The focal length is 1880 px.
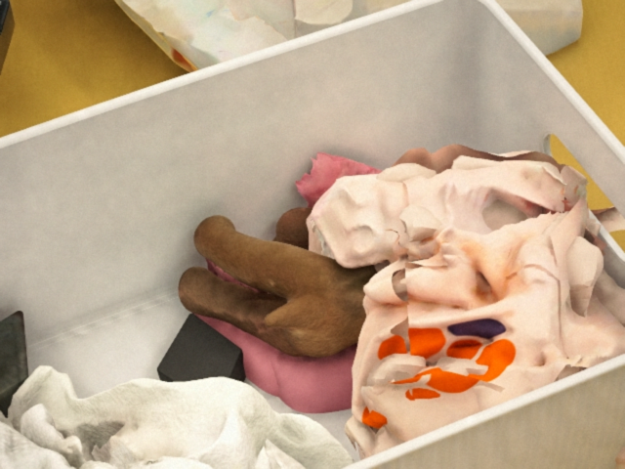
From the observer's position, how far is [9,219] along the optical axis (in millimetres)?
1054

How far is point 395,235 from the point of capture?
102.8cm

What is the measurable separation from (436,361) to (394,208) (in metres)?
0.092

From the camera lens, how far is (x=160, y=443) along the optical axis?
38.27 inches

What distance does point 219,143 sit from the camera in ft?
3.574

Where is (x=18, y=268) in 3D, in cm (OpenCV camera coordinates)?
(-16.9, 1.9, 108.0)

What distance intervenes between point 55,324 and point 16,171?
12.5 centimetres

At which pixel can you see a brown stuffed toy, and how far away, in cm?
[312,314], 104.7 cm

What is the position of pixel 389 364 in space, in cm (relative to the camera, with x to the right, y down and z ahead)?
(4.0, 6.8, 97.3)

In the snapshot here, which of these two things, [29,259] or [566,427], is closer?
[566,427]

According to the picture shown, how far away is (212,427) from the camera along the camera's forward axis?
969 millimetres

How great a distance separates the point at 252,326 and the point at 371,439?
0.121 meters

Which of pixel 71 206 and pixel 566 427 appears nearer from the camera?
pixel 566 427

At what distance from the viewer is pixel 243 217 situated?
1.136 meters

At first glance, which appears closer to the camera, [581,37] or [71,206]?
[71,206]

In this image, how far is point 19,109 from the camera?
1274 mm

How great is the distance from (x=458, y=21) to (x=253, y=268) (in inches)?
7.56

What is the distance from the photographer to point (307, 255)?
106.4cm
